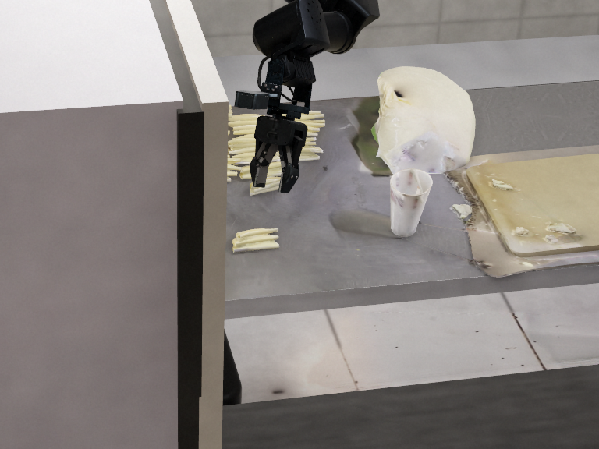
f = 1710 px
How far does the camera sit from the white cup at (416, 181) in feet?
10.4 feet
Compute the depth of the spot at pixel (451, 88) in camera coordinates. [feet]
11.5 feet
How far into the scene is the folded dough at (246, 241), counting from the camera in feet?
10.1 feet
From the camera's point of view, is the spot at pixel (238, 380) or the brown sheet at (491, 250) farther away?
the spot at pixel (238, 380)
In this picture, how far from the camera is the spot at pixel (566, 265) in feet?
10.2 feet
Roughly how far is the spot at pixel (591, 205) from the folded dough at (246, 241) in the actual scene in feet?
2.2 feet
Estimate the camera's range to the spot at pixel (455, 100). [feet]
11.3 feet
